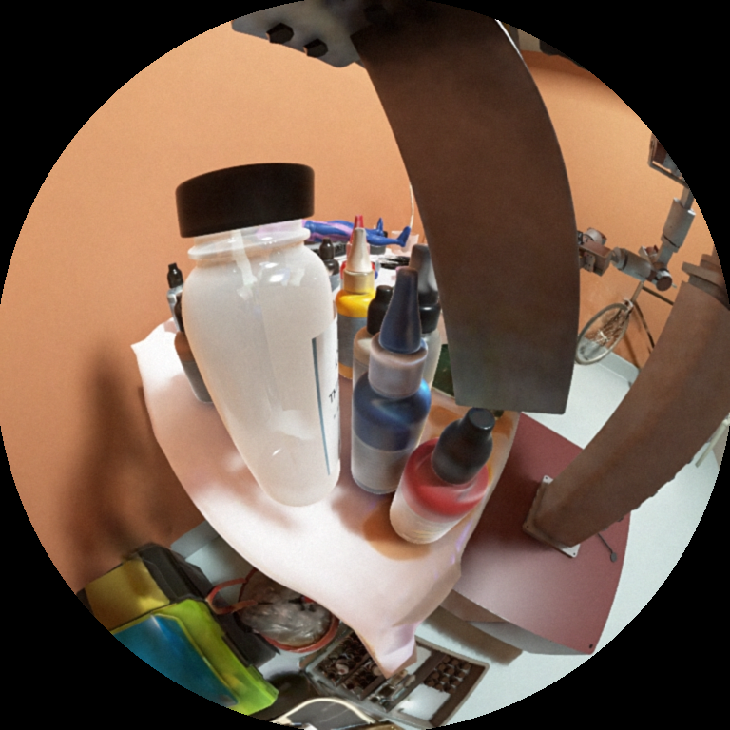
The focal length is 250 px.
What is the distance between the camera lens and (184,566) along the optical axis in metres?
0.369

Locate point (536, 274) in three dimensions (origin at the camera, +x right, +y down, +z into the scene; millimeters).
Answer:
(24, -13, 28)

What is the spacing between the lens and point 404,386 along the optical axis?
0.090 metres

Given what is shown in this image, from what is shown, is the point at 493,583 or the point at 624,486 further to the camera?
the point at 493,583

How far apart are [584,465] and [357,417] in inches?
20.74

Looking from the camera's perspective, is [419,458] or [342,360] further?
[342,360]

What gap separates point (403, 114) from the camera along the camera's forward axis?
0.077 ft

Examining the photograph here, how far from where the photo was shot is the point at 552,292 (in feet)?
0.092

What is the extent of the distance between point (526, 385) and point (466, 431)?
0.036 metres

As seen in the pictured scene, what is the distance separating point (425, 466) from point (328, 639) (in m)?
0.641

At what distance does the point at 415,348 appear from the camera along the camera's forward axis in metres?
0.086

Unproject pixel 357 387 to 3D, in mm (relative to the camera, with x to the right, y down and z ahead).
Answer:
(-3, 9, 103)

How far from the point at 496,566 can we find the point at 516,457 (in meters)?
0.309

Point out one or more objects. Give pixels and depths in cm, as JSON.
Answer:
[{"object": "red paint bottle", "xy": [420, 503], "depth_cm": 8.2}, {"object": "large translucent bottle", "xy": [277, 301], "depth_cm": 5.7}]

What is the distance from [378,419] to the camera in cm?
9.4

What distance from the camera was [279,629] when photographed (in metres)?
0.332

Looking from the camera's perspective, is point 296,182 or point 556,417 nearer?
point 296,182

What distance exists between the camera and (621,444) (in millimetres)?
240
